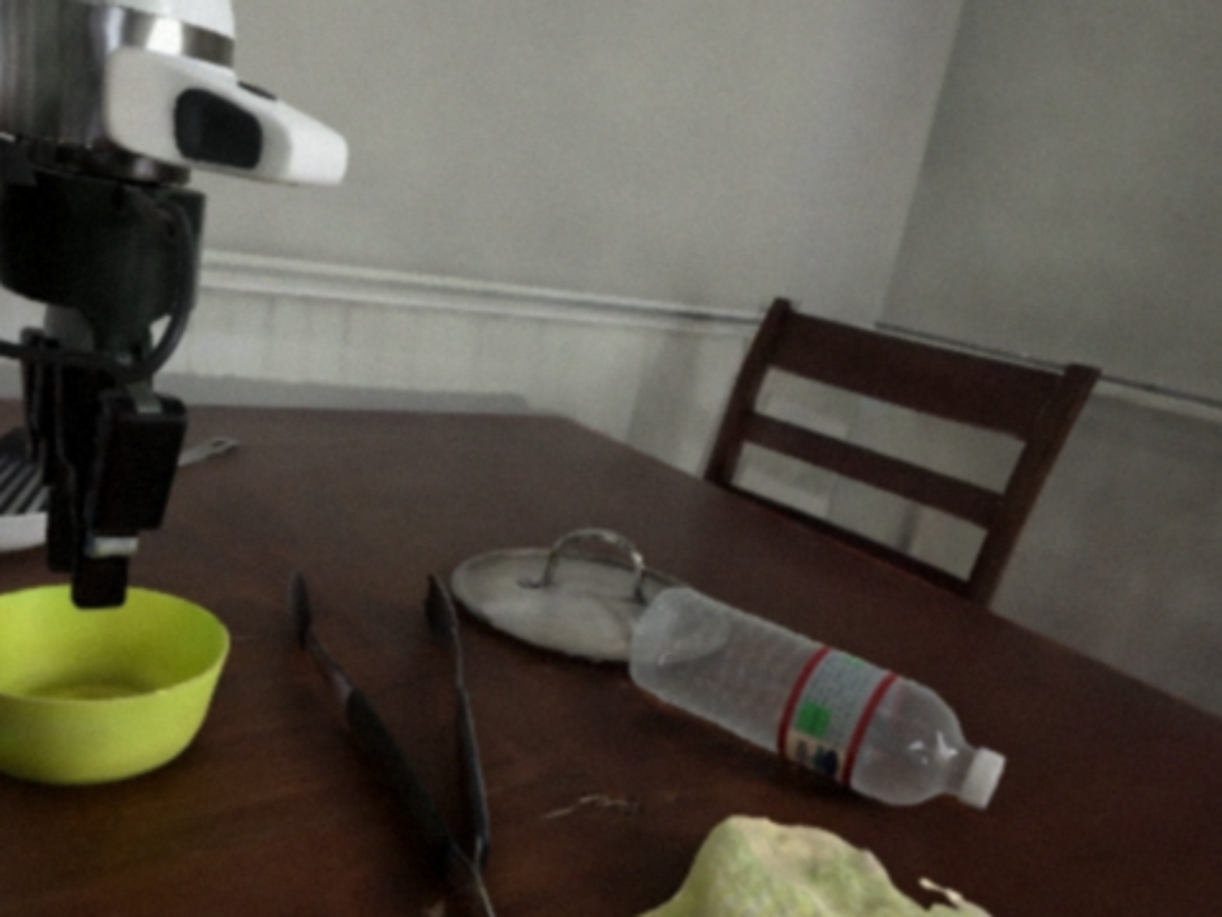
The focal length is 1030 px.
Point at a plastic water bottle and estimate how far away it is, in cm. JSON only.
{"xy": [821, 732], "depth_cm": 51.9}
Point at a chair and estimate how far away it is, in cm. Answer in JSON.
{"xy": [983, 403], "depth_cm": 111.3}
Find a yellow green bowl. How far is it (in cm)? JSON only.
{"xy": [54, 686], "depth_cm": 50.2}
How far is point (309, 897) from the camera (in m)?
0.39
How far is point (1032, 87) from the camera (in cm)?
141.0
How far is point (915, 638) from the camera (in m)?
0.77
